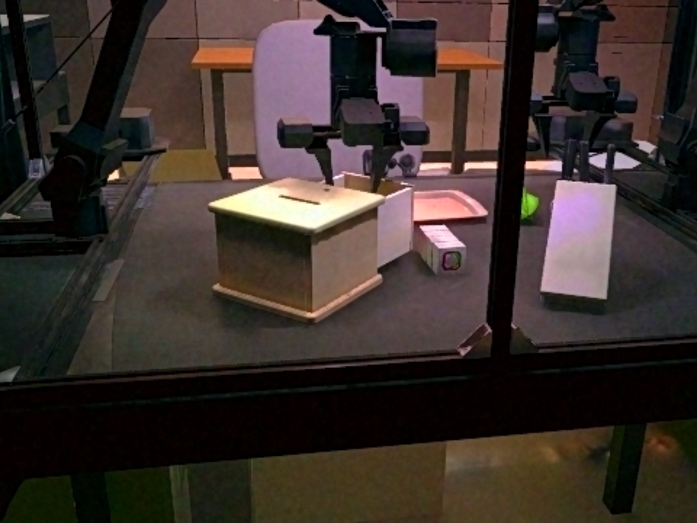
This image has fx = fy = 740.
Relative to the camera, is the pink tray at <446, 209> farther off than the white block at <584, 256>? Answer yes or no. Yes.
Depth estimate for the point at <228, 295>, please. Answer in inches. 34.1
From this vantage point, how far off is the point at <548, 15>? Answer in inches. 40.7
